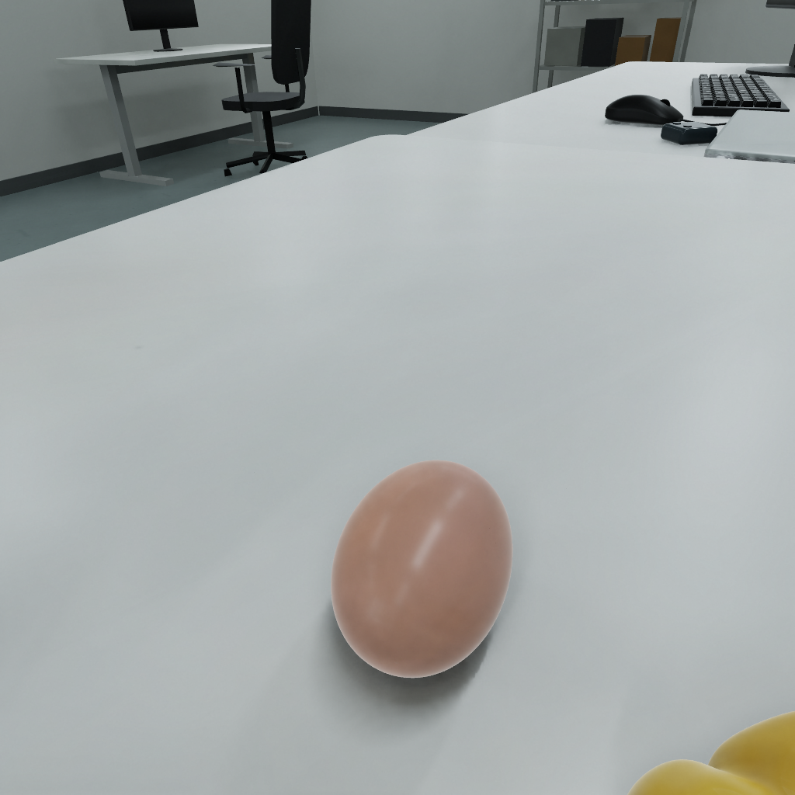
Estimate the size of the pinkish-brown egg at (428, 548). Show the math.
Real size ≈ 5.3 cm
Opposite edges: (387, 673), (457, 462)
Apparent size = √((457 − 387)² + (673 − 462)²) = 222 px
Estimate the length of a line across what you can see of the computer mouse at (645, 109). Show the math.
Real size ≈ 10.5 cm
Opposite edges: (607, 106), (679, 112)
Apparent size = √((679 − 607)² + (112 − 106)²) = 72 px
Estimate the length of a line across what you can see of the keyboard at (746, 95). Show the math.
Real size ≈ 14.5 cm
Opposite edges: (691, 94), (777, 96)
Apparent size = √((777 − 691)² + (96 − 94)²) = 86 px
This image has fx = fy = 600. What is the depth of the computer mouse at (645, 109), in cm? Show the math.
Depth = focal length × real size ÷ apparent size = 600 × 10.5 ÷ 72 = 87.5 cm
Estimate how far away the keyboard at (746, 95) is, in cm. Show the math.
Depth = focal length × real size ÷ apparent size = 600 × 14.5 ÷ 86 = 101.2 cm
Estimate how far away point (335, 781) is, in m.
0.131
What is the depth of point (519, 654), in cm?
15.5
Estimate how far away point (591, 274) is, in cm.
36.9
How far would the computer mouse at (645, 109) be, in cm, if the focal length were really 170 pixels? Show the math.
Depth = focal length × real size ÷ apparent size = 170 × 10.5 ÷ 72 = 24.8 cm
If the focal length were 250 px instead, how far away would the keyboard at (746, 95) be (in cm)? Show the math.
Depth = focal length × real size ÷ apparent size = 250 × 14.5 ÷ 86 = 42.2 cm
